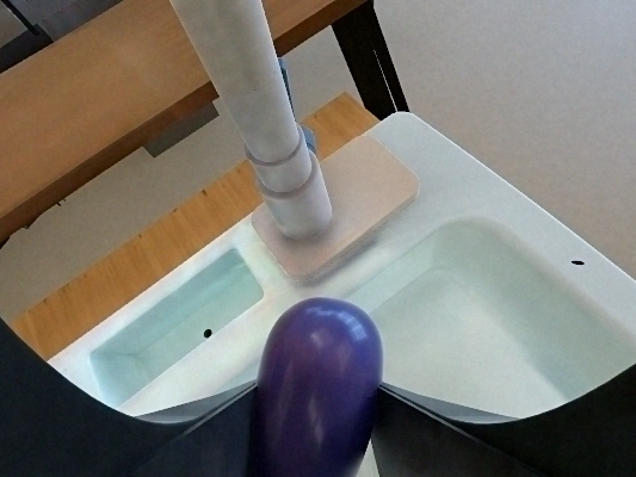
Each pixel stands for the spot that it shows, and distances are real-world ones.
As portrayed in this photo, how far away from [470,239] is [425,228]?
30mm

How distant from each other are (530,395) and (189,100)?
27.2cm

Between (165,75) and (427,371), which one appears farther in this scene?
(165,75)

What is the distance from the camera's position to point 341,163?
0.603 ft

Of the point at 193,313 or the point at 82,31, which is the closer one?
the point at 193,313

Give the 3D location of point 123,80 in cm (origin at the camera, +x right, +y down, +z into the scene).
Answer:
(-13.8, -11.2, 23.0)

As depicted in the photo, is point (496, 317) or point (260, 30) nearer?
point (260, 30)

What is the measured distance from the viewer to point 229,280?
0.204 m

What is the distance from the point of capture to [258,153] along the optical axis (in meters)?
0.113

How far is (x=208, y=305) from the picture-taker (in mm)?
208

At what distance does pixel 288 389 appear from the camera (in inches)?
3.51

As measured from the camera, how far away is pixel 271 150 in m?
0.111

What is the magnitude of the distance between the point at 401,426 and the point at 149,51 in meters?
0.281

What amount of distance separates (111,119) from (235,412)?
220 mm

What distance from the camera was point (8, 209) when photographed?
0.198m

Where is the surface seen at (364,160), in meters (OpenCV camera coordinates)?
(0.025, -0.043, 0.183)

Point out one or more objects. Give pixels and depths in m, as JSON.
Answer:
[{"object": "white faucet", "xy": [247, 42], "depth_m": 0.077}, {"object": "purple eggplant", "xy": [314, 396], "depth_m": 0.087}]

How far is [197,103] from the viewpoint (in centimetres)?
22.3
